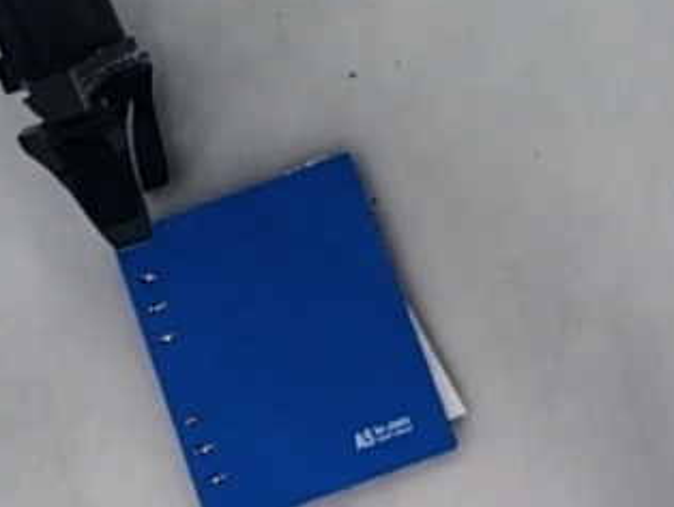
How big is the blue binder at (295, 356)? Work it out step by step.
Real size ~ 18.7 cm
Edges: (236, 193), (343, 489)
Size in pixels = sqrt((343 - 236)**2 + (489 - 193)**2) = 315 px
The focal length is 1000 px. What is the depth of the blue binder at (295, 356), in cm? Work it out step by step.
Distance from the camera = focal length * real size / size in pixels = 1000 * 18.7 / 315 = 59.4 cm
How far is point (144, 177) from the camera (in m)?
0.61
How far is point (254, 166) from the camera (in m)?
0.62
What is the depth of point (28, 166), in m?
0.64
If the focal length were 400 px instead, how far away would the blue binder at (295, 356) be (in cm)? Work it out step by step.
Distance from the camera = focal length * real size / size in pixels = 400 * 18.7 / 315 = 23.7 cm
